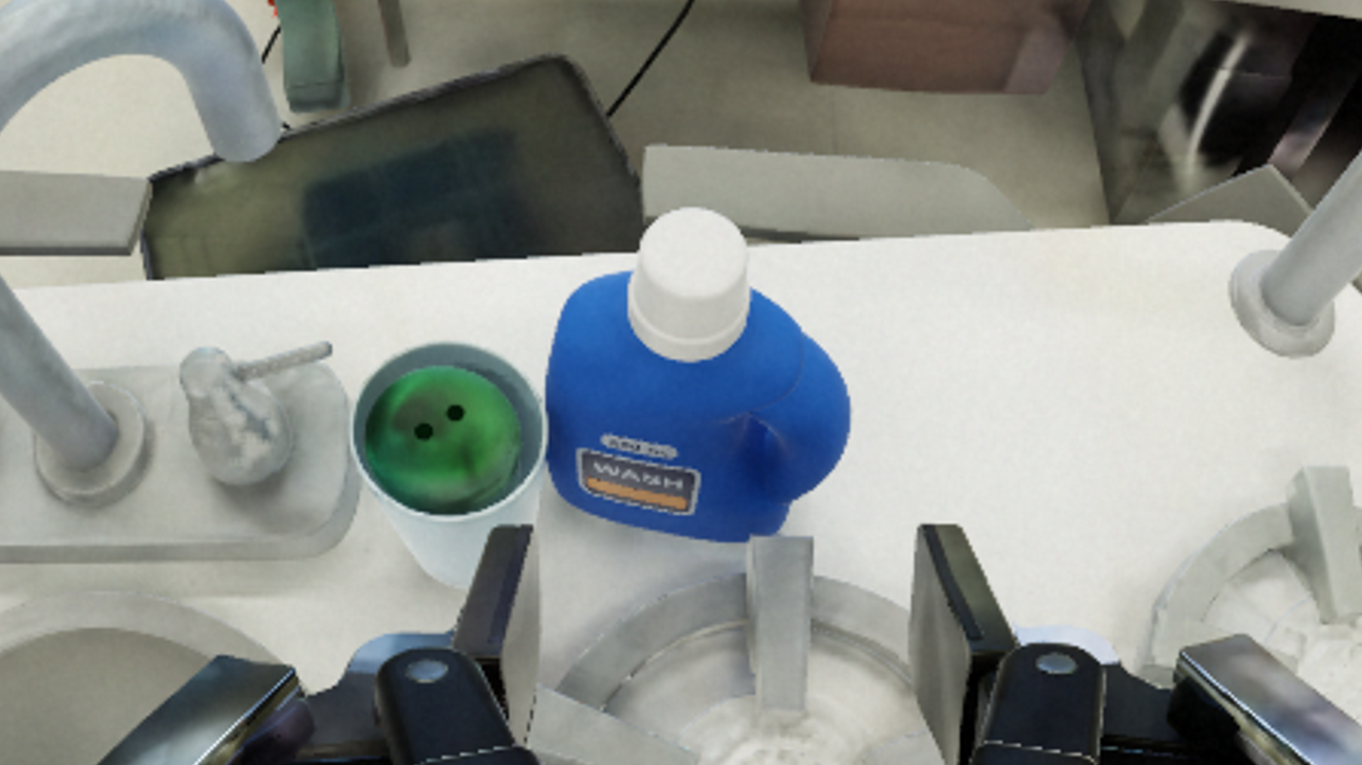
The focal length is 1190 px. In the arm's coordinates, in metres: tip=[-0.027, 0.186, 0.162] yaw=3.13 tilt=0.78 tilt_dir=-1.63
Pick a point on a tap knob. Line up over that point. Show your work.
Tap knob: pixel (223, 406)
Spot straight below the gripper: (676, 736)
Offset right in the picture ≈ -0.116 m
Offset up in the picture ≈ 0.071 m
Picture right, in the arm's axes = (cos(yaw), sin(yaw)) = (cos(3.13), sin(3.13)) = (-1.000, 0.012)
Picture up, in the arm's axes = (-sin(yaw), cos(yaw)) = (-0.012, -1.000)
Move = offset right × picture right + offset up × picture up = -0.116 × (-1.000, 0.012) + 0.071 × (-0.012, -1.000) = (0.115, -0.072) m
Goal = tip + move = (-0.027, 0.186) + (0.115, -0.072) = (0.088, 0.114) m
Distance to move = √(0.115² + (-0.072)²) = 0.136 m
Lined up before the move (within 0.02 m)? 0.136 ≥ 0.02, so no
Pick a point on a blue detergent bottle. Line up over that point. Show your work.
Blue detergent bottle: pixel (735, 437)
Spot straight below the gripper: (676, 736)
Offset right in the picture ≈ 0.011 m
Offset up in the picture ≈ 0.062 m
Picture right, in the arm's axes = (cos(yaw), sin(yaw)) = (cos(3.13), sin(3.13)) = (-1.000, 0.012)
Picture up, in the arm's axes = (-sin(yaw), cos(yaw)) = (-0.012, -1.000)
Move = offset right × picture right + offset up × picture up = 0.011 × (-1.000, 0.012) + 0.062 × (-0.012, -1.000) = (-0.012, -0.062) m
Goal = tip + move = (-0.027, 0.186) + (-0.012, -0.062) = (-0.039, 0.124) m
Distance to move = √((-0.012)² + (-0.062)²) = 0.063 m
Lined up before the move (within 0.02 m)? 0.063 ≥ 0.02, so no
